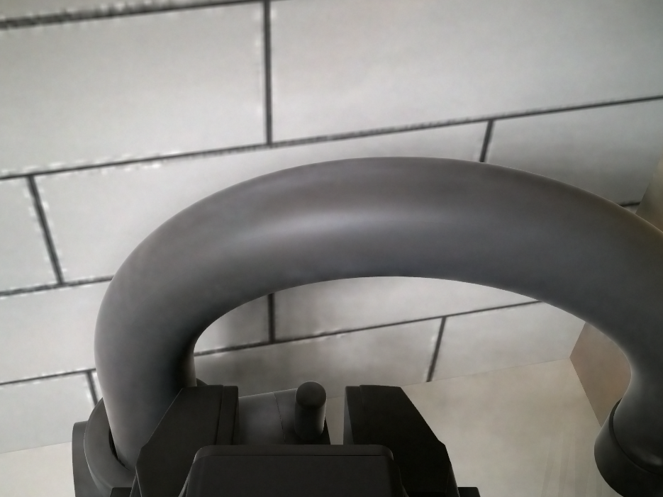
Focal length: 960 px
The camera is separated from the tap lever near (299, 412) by 22.2 cm.
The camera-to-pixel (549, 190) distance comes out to 15.2 cm.
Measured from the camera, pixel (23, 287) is 21.9 cm away.
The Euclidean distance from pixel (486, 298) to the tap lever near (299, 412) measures 6.9 cm.
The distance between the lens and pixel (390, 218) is 14.8 cm.
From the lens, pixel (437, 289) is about 25.5 cm away.
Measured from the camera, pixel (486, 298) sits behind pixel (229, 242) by 10.8 cm.
